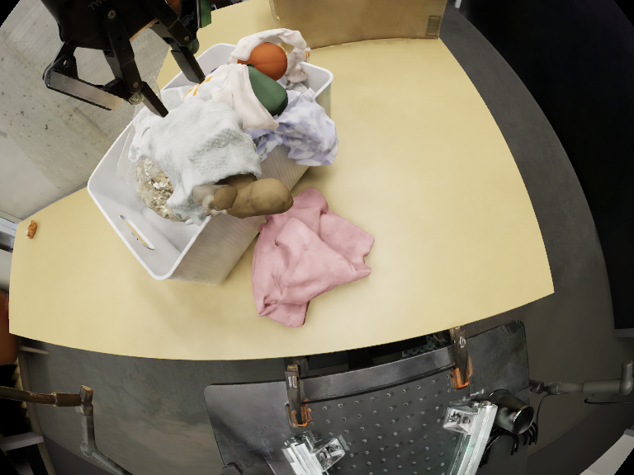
the pale printed cloth at pixel (243,102) depth from viewpoint (inches): 11
lens-to-pink cloth at pixel (287,266) distance (inches): 14
camera-to-white towel at pixel (192,130) distance (inches): 11
est. distance the pale printed cloth at pixel (243,102) to the pink cloth at pixel (287,266) (inches): 9
closer one (the spot at (288,157), the spot at (243,68)): spot at (243,68)
